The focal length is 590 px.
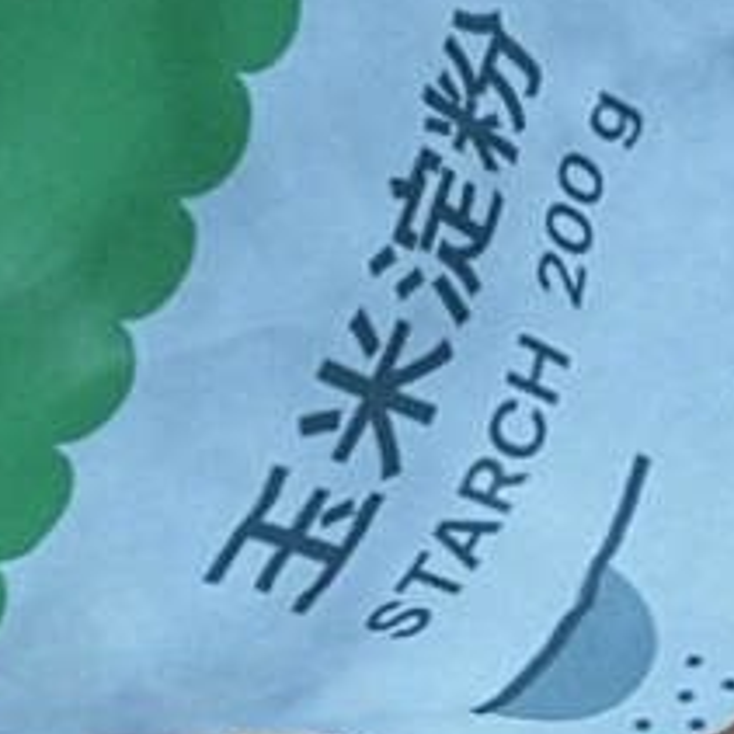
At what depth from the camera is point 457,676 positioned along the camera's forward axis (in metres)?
0.09

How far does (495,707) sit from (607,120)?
8.6cm

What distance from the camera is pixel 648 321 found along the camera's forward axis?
8.4cm

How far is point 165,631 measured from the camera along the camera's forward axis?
8.0cm

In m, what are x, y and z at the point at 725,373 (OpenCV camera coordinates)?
(0.050, 0.000, 0.084)

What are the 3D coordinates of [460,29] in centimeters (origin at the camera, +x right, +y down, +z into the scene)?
(1.3, -4.7, 7.6)

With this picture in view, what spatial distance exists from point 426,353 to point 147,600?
47 millimetres

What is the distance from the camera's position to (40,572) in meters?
0.07

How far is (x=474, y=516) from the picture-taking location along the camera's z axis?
0.08 m

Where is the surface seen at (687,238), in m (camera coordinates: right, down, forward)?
(0.047, -0.020, 0.086)

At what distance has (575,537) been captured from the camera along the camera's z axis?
0.267 feet

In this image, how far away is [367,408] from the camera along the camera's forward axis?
7.4cm

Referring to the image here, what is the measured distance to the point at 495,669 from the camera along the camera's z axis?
86mm

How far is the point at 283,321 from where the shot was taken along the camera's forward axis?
0.07 metres
